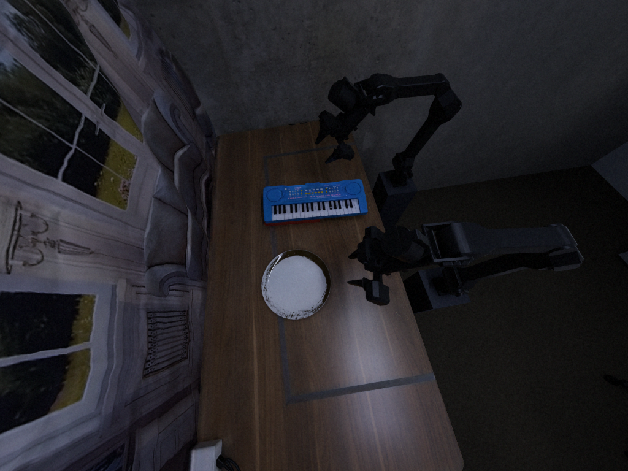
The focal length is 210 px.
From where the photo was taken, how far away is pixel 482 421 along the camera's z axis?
1.252 meters

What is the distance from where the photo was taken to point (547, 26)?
0.940 m

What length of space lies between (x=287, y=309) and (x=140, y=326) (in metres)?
0.413

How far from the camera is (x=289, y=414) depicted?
0.621 m

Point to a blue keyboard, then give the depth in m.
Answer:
(296, 208), 0.846 m

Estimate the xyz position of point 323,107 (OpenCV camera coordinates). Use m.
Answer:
(0.052, -0.699, 1.122)

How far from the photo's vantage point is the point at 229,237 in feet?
2.913

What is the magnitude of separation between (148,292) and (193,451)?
0.456m

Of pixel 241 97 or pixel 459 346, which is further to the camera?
pixel 459 346

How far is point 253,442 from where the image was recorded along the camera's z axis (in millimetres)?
598

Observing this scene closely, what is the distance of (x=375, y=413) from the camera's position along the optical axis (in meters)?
0.613

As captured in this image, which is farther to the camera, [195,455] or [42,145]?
[195,455]

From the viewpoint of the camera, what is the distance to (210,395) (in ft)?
2.131

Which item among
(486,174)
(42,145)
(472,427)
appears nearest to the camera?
(42,145)

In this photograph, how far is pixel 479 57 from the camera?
3.340ft

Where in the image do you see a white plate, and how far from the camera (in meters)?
(294, 294), 0.770 meters

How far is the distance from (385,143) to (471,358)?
1.570 metres

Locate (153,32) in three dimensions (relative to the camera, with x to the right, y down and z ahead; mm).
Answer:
(-580, -733, 744)

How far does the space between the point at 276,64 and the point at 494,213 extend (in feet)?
6.866
